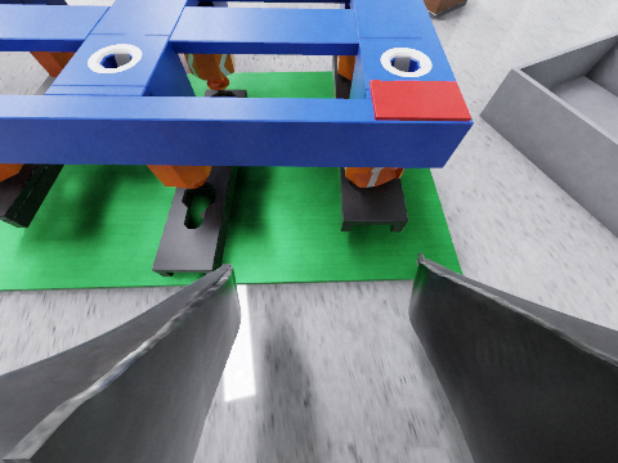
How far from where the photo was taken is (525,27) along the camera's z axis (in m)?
0.239

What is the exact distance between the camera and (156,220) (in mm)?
141

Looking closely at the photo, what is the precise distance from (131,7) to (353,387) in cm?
16.7

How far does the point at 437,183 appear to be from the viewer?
157 millimetres

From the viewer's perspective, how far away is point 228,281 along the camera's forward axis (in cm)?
7.0

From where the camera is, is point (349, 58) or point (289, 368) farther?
point (349, 58)

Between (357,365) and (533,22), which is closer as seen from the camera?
(357,365)

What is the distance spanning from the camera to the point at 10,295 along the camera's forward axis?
12.7 centimetres

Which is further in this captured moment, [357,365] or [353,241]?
[353,241]

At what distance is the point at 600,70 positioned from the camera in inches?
7.44

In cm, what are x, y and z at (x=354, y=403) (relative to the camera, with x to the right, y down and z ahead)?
(1.9, 7.2, 10.6)

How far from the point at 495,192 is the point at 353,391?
13.9 centimetres

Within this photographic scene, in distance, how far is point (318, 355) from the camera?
0.114 metres

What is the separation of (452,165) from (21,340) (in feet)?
0.810

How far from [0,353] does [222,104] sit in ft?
0.502

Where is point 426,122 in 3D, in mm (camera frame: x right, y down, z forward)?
(30, -27, 64)

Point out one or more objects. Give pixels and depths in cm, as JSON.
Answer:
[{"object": "black bar", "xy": [358, 207], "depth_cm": 11.2}, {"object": "bin", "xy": [613, 160], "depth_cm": 12.8}]

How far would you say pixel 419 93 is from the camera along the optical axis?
0.220 feet
